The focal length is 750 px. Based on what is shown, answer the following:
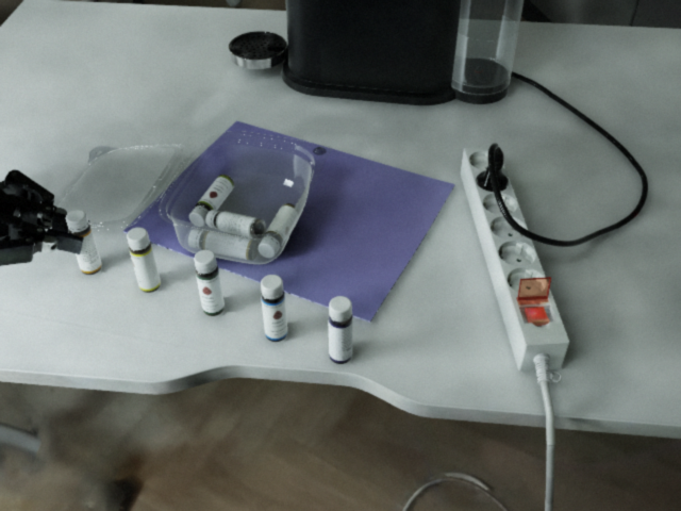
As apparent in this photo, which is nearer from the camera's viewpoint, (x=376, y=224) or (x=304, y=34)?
(x=376, y=224)

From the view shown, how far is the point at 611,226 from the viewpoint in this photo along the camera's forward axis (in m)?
0.890

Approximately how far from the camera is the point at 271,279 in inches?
28.78

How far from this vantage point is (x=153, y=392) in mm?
751

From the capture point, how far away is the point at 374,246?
876mm

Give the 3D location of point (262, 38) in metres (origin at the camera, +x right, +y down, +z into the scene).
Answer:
(-0.122, -0.337, 1.171)

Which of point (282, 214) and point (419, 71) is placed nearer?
point (282, 214)

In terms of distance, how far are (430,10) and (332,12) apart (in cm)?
13.3

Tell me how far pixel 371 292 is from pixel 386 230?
0.339 ft

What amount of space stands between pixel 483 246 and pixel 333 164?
0.239 m

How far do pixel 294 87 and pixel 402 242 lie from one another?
0.365 meters

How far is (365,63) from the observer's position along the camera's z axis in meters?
1.073

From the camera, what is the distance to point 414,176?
97.1 centimetres

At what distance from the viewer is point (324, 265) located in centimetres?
85.3

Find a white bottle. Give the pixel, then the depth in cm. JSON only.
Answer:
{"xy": [93, 262], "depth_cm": 83.4}

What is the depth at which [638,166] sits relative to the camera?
0.974 m

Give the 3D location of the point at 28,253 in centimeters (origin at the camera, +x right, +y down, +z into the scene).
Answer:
(-32.3, -0.2, 77.7)

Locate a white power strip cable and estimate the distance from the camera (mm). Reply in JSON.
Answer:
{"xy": [548, 410], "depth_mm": 703}

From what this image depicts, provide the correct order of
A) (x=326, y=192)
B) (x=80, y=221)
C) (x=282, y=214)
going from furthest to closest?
1. (x=326, y=192)
2. (x=282, y=214)
3. (x=80, y=221)
